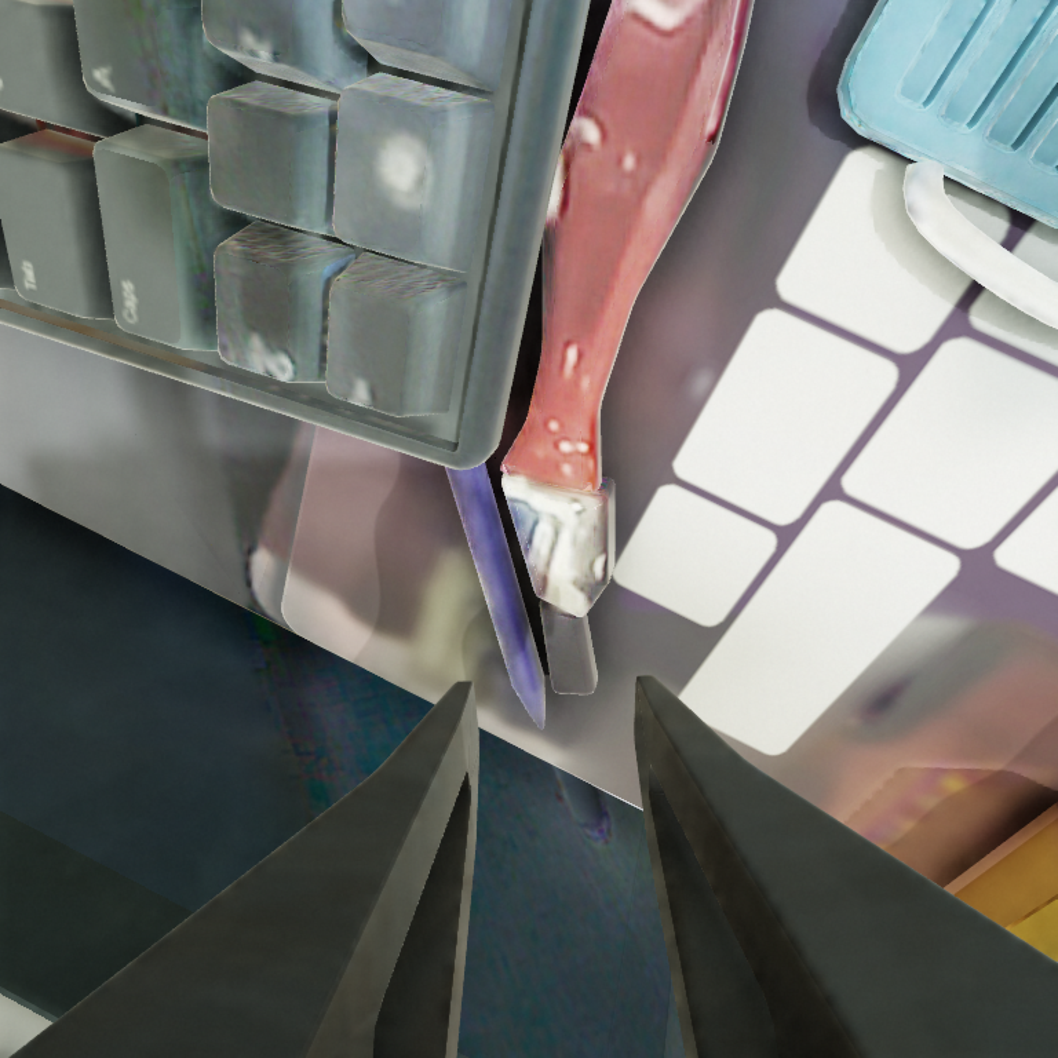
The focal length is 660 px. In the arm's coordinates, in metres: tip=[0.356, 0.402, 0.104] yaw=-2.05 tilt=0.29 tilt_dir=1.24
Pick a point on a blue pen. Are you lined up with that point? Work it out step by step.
Blue pen: at (526, 682)
Going straight down, the gripper lands at: (592, 601)
Offset right in the image ≈ -0.017 m
Offset up in the image ≈ -0.029 m
Image right, in the arm's axes = (cos(yaw), sin(yaw)) = (cos(-2.05), sin(-2.05)) = (-0.461, -0.887)
Image up, in the arm's axes = (-sin(yaw), cos(yaw)) = (0.887, -0.461)
Move = offset right × image right + offset up × image up = -0.017 × (-0.461, -0.887) + (-0.029) × (0.887, -0.461) = (-0.018, 0.028) m
New position = tip + move = (0.356, 0.402) + (-0.018, 0.028) = (0.338, 0.430) m
Distance to move = √((-0.018)² + 0.028²) = 0.033 m
Lined up (within 0.02 m)? 0.033 ≥ 0.02, so no
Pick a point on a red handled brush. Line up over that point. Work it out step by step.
Red handled brush: at (648, 64)
Going straight down, the gripper lands at: (592, 601)
Offset right in the image ≈ 0.008 m
Offset up in the image ≈ 0.093 m
Image right, in the arm's axes = (cos(yaw), sin(yaw)) = (cos(-2.05), sin(-2.05)) = (-0.461, -0.887)
Image up, in the arm's axes = (-sin(yaw), cos(yaw)) = (0.887, -0.461)
Move = offset right × image right + offset up × image up = 0.008 × (-0.461, -0.887) + 0.093 × (0.887, -0.461) = (0.079, -0.050) m
New position = tip + move = (0.356, 0.402) + (0.079, -0.050) = (0.435, 0.352) m
Distance to move = √(0.079² + (-0.050)²) = 0.093 m
Already lined up (within 0.02 m)? 0.093 ≥ 0.02, so no
